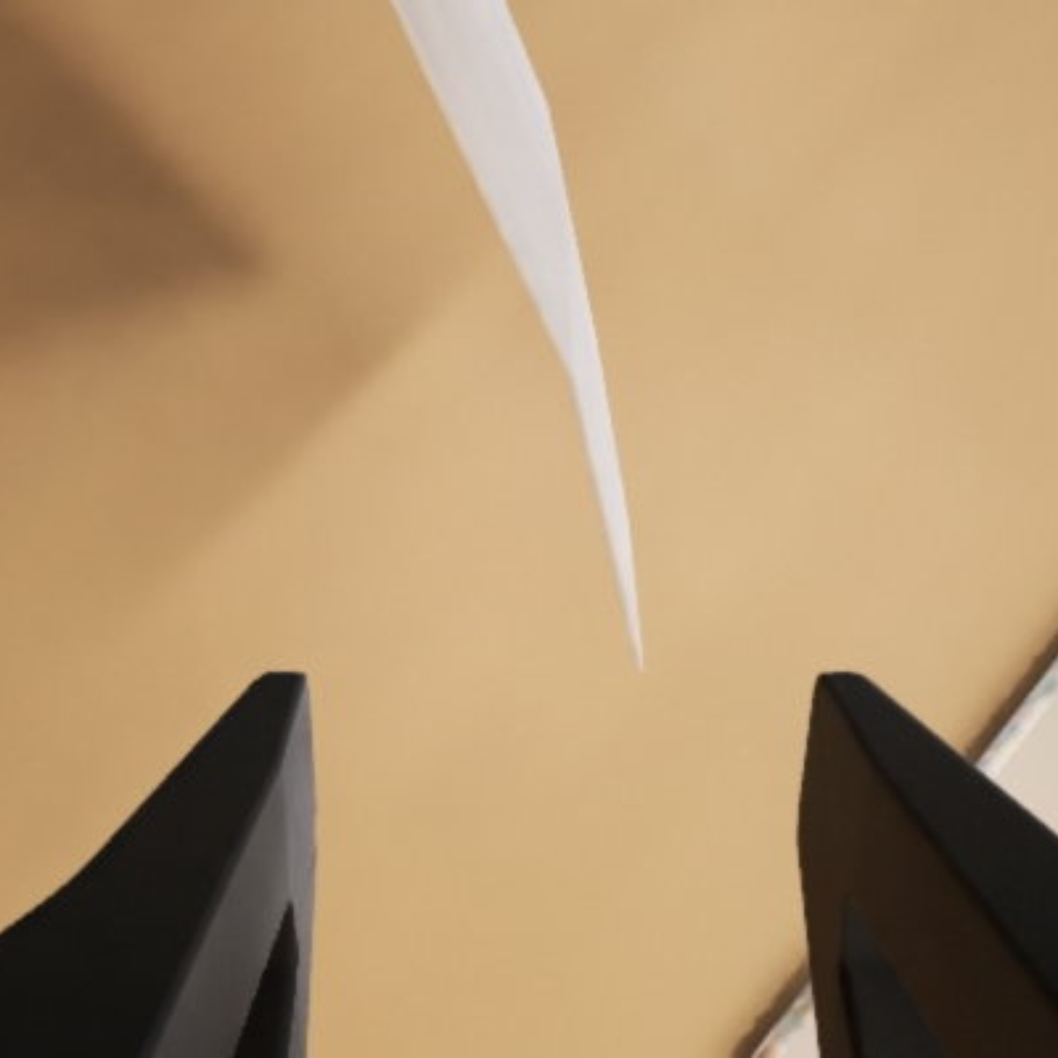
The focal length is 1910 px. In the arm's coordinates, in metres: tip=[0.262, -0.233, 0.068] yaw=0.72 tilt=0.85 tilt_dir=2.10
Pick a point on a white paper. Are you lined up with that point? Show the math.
White paper: at (485, 40)
Spot straight below the gripper: (310, 862)
Offset right in the picture ≈ 0.003 m
Offset up in the picture ≈ 0.067 m
Picture right, in the arm's axes = (cos(yaw), sin(yaw)) = (cos(0.72), sin(0.72)) = (0.752, 0.659)
Picture up, in the arm's axes = (-sin(yaw), cos(yaw)) = (-0.659, 0.752)
Move = offset right × picture right + offset up × picture up = 0.003 × (0.752, 0.659) + 0.067 × (-0.659, 0.752) = (-0.042, 0.052) m
Target = tip + move = (0.262, -0.233) + (-0.042, 0.052) = (0.220, -0.181) m
Length of the move = √((-0.042)² + 0.052²) = 0.067 m
Lined up (within 0.02 m)? 0.067 ≥ 0.02, so no
